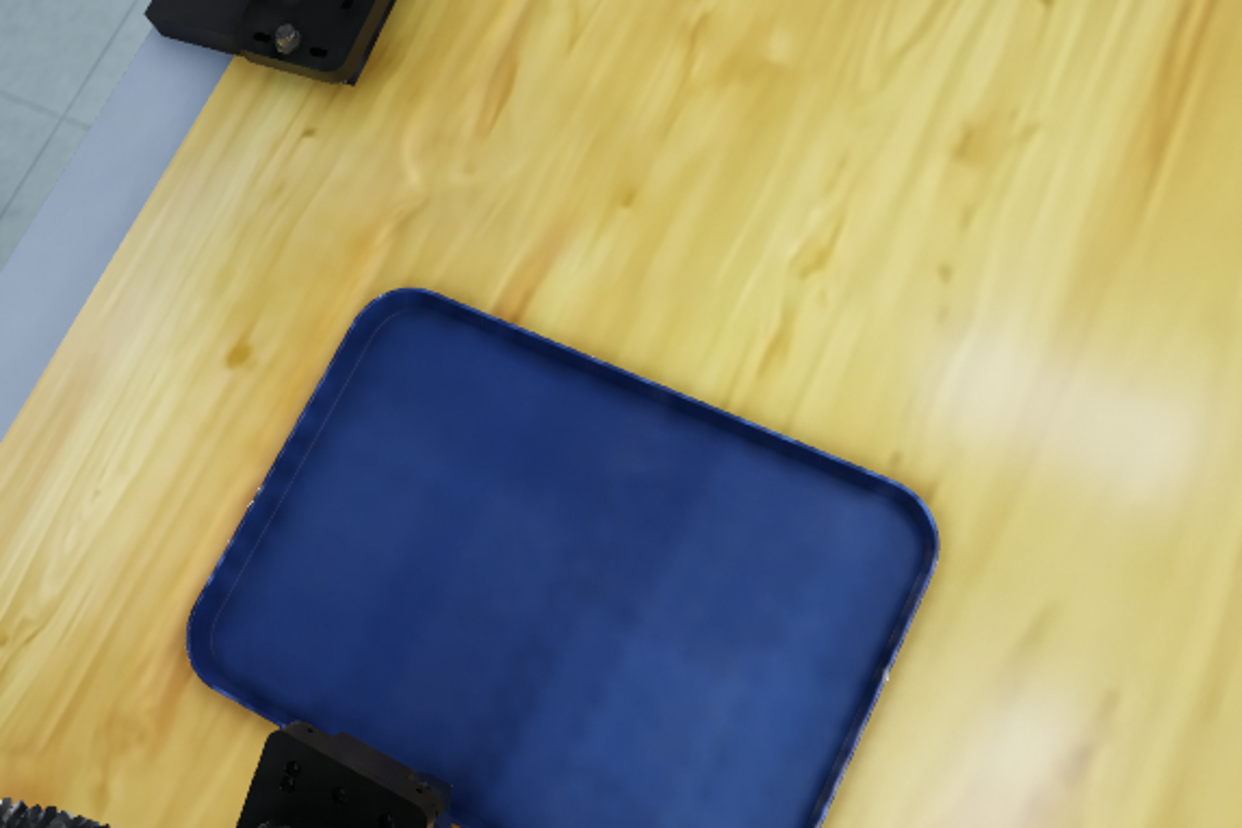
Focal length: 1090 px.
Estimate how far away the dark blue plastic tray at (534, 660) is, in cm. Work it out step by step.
Real span ≈ 30.2 cm
Opposite edges: (262, 481), (855, 745)
Apparent span = sqrt((855 - 262)^2 + (745 - 481)^2) = 649 px
Distance = focal length * real span / apparent span = 1090 * 30.2 / 649 = 50.7 cm
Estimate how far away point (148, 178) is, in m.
0.60
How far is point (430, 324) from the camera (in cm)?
54.3
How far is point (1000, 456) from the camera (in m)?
0.48
